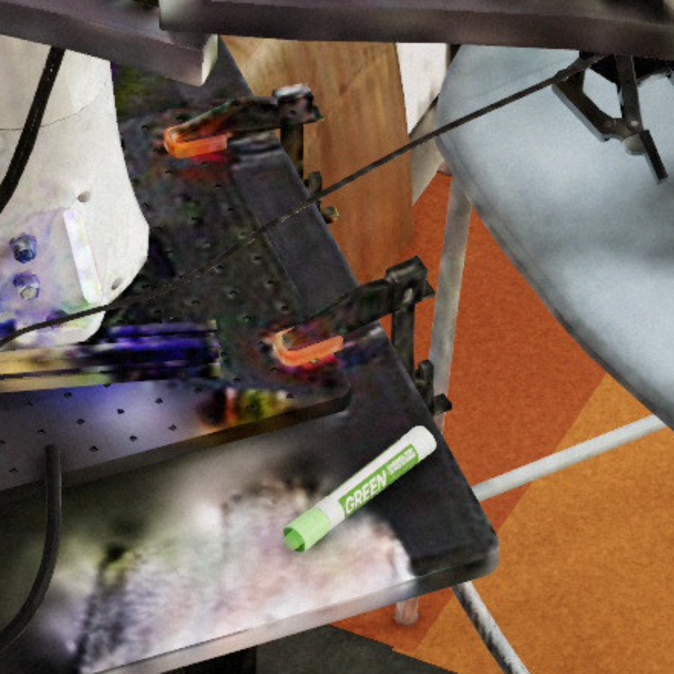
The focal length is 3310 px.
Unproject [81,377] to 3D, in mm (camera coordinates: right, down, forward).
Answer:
(-157, 25, 2038)

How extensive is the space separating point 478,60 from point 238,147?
352mm

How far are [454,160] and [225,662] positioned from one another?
0.43m

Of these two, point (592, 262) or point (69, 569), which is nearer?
point (69, 569)

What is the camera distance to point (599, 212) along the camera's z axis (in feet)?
7.99

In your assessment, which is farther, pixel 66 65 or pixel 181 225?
pixel 181 225

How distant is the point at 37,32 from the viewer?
5.052 feet

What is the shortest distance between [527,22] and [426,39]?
47mm

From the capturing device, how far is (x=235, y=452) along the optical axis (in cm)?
202.2

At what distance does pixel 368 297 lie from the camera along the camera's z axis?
2.06m

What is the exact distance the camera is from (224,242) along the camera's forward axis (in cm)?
214.3

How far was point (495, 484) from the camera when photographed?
287.6cm

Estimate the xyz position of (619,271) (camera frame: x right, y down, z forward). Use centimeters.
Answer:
(20.4, -4.7, 239.2)

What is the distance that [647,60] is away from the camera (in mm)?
2388

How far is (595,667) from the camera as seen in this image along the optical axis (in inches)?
114.63

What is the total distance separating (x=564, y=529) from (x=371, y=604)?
110.7 cm

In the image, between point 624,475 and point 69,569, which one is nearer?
point 69,569
